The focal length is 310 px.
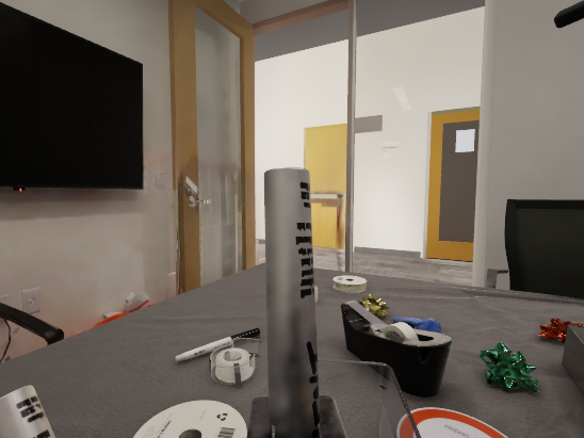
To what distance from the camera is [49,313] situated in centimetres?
149.7

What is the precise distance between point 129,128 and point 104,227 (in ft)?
1.929

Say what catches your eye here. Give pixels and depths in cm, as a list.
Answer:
- black tape dispenser [369,340]: 42.0 cm
- tape roll [238,365]: 38.5 cm
- green bow [513,372]: 38.7 cm

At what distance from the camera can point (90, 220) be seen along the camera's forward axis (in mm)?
1664

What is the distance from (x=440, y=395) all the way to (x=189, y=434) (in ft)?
0.919

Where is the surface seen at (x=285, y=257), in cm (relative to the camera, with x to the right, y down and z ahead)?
(-0.2, 1.0, 7.8)

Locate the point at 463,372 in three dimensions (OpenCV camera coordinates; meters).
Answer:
(0.223, 0.202, 0.421)

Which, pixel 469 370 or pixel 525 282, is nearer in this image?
pixel 469 370

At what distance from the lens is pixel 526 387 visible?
390 millimetres

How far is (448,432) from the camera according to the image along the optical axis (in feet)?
0.922

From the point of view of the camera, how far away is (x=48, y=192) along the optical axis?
4.834ft

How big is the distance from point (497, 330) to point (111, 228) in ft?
6.185

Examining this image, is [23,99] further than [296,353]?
Yes

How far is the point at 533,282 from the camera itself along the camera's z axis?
1335 millimetres

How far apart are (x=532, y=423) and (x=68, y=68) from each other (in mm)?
1925

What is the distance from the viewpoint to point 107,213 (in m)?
1.752

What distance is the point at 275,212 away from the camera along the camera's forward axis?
0.260ft

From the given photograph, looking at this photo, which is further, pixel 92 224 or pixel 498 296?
pixel 92 224
